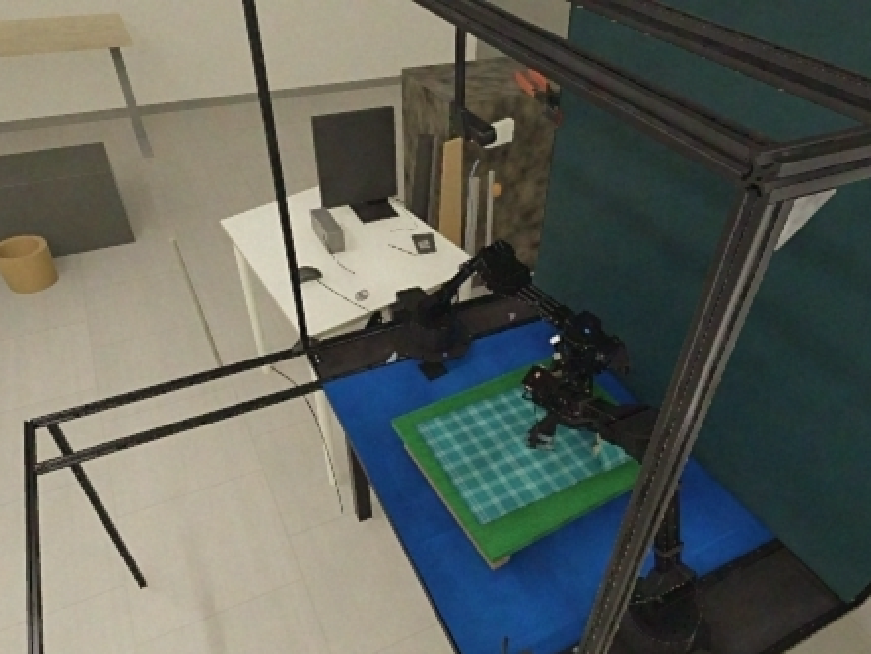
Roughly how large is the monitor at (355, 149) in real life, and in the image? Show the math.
Actual span ≈ 38.1 cm
Opposite edges: (351, 110), (365, 222)
Apparent span = √((365 - 351)² + (222 - 110)²) = 113 px
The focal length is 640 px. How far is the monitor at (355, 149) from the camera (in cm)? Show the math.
Depth = focal length × actual span / apparent span = 640 × 38.1 / 113 = 215.8 cm
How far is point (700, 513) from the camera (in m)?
1.400
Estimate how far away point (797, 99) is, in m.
1.060
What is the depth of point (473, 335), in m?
1.803
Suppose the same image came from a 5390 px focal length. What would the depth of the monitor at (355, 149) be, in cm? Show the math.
Depth = focal length × actual span / apparent span = 5390 × 38.1 / 113 = 1817.3 cm
